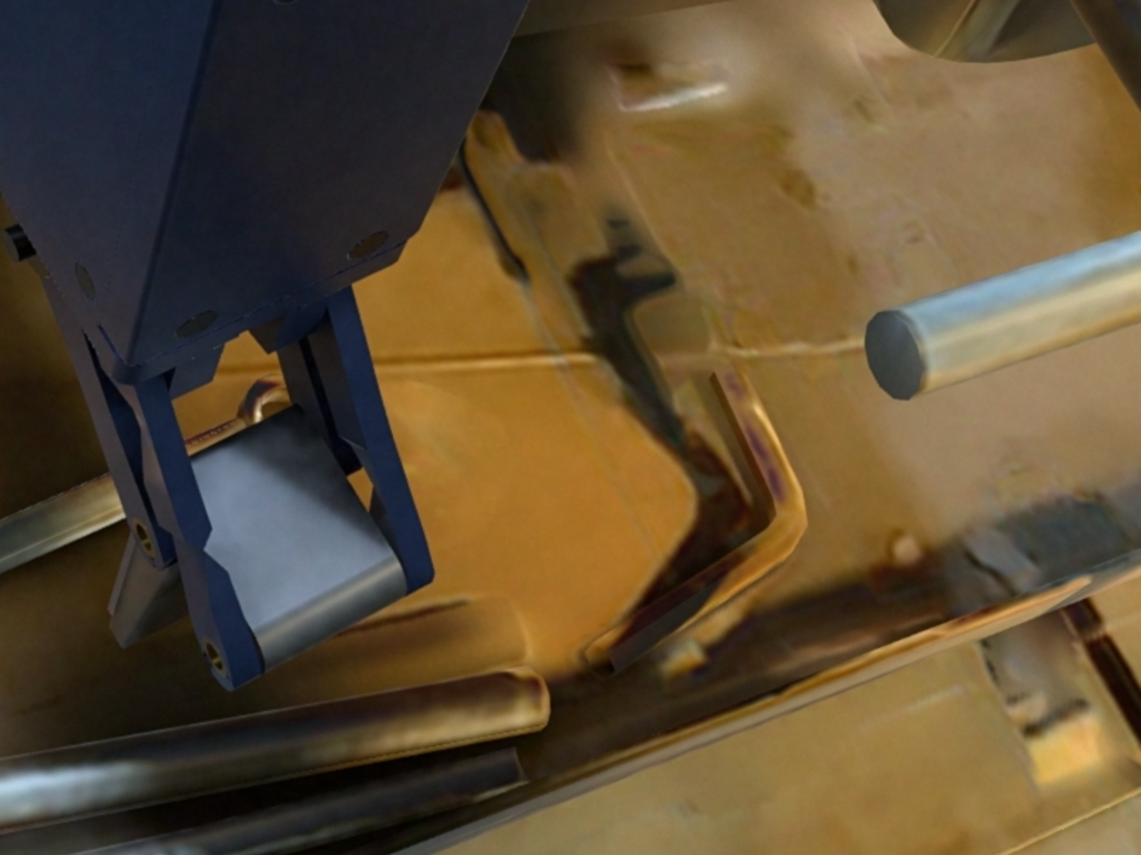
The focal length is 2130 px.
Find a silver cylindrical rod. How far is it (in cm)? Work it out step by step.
Position in the image: (920, 329)
Opposite edges: (996, 275), (1025, 361)
Size in the image = sqrt((1025 - 996)**2 + (361 - 275)**2) = 91 px
True size ~ 1.1 cm
Depth = focal length * true size / size in the image = 2130 * 1.1 / 91 = 25.7 cm
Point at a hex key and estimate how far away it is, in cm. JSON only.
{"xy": [606, 653], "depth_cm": 42.9}
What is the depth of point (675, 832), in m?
0.485
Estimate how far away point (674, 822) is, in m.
0.486
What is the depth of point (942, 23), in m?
0.355
